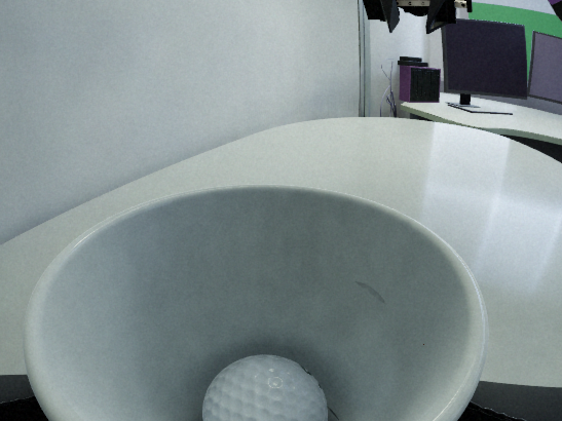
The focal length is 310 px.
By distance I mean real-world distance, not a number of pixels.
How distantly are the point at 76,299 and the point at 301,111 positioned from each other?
113.4 cm

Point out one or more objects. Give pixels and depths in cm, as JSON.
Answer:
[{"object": "white golf ball", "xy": [245, 396], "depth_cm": 8.0}]

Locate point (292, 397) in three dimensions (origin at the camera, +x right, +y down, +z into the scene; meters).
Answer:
(0.004, 0.055, 0.081)

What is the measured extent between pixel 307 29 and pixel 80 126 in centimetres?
84.3

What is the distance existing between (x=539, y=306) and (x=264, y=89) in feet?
3.024

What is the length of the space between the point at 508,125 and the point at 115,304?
147.6 cm

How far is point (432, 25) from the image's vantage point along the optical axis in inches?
12.74

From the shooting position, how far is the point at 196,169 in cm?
65.8

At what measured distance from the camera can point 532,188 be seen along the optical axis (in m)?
0.494

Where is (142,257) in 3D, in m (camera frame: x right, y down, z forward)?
(-0.037, 0.013, 0.078)

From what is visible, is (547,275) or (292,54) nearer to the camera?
(547,275)

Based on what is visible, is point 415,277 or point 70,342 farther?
point 415,277

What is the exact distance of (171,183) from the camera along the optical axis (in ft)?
1.954

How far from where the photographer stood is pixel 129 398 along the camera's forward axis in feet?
0.208

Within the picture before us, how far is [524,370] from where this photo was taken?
18.1 centimetres

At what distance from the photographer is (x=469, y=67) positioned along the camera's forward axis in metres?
1.234

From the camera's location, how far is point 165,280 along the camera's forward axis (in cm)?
8.5

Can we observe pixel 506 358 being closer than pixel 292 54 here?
Yes
